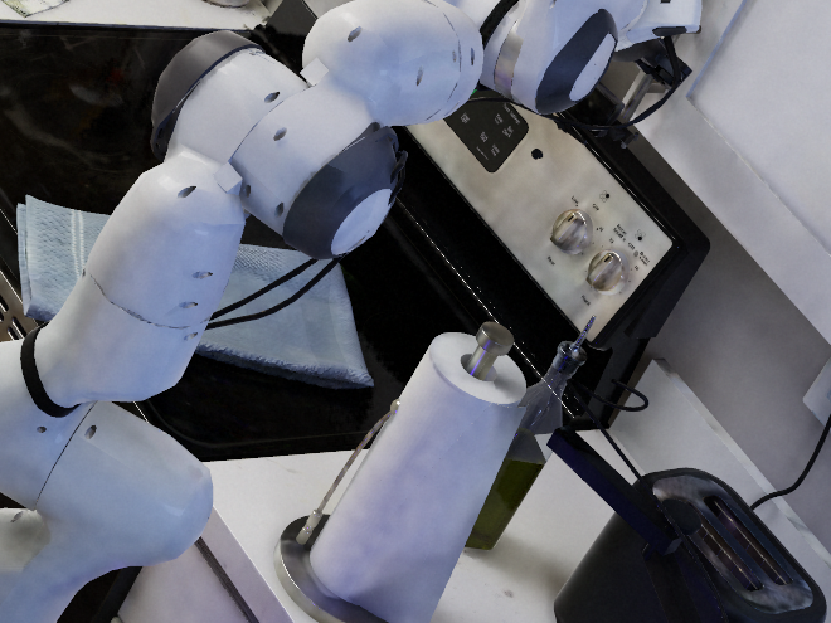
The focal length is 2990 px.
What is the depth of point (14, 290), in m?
3.268
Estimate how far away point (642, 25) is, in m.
2.778
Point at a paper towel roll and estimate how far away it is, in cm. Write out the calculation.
Location: (364, 545)
Edge pixels: (369, 448), (483, 504)
Size in pixels = sqrt((483 - 369)**2 + (504 - 448)**2) = 127 px
Actual size ~ 12.5 cm
Distance = focal length * actual size / size in pixels = 2990 * 12.5 / 127 = 294.3 cm
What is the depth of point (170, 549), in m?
2.469
